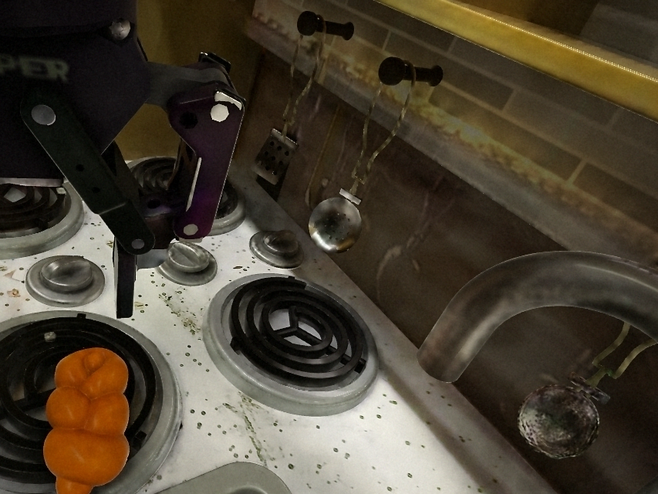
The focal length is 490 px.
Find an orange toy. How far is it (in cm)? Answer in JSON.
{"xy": [82, 451], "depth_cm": 21.7}
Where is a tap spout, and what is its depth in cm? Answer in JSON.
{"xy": [628, 284], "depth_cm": 14.8}
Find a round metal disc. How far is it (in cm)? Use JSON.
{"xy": [556, 423], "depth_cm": 26.4}
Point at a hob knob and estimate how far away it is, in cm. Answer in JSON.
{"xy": [187, 256], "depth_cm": 39.7}
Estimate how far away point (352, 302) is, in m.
0.43
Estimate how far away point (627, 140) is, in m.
0.25
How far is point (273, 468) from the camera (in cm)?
28.0
